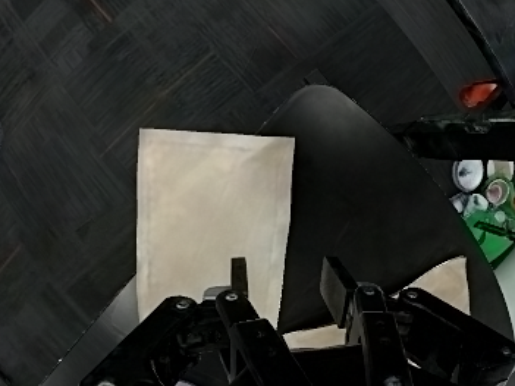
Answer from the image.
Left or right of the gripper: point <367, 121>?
For point <367, 121>, it's right.
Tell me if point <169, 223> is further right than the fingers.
No.
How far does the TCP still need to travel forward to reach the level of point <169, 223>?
Something like 6.1 cm.
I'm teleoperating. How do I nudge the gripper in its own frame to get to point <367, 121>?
It's 6.9 cm right, 8.0 cm up and 6.3 cm forward in the gripper's frame.
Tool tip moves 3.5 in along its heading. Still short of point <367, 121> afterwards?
No.
